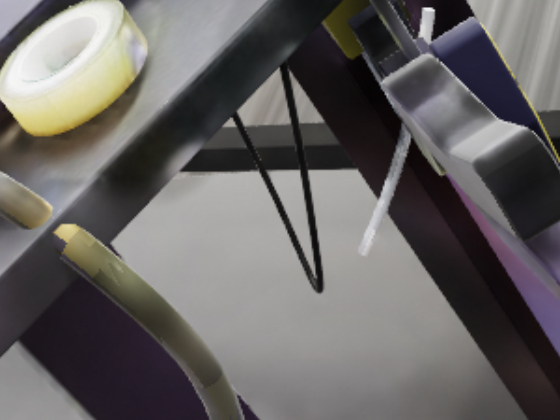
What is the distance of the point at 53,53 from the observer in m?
0.390

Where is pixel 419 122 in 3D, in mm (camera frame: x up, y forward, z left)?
(24, 348, -38)

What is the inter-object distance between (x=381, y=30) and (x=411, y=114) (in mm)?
67

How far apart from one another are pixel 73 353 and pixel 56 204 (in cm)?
33.2

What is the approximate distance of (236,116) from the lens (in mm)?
634

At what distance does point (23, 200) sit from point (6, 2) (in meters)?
0.097

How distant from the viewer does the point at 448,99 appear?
1.139ft

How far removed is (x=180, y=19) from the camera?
383 mm

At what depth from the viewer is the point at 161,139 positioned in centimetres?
35.2

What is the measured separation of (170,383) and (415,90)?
0.385 metres

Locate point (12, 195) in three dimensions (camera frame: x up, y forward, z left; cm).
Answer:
(0.4, 34.3, 7.2)

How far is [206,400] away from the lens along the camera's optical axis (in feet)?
1.236

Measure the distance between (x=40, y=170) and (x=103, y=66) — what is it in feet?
0.114

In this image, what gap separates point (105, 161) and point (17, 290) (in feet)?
0.137

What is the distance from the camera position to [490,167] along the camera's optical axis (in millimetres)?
304

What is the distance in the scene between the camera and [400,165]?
1.584 feet

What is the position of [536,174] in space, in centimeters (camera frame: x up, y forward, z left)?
(0.8, 30.4, -6.0)

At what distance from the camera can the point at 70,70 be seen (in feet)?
1.187
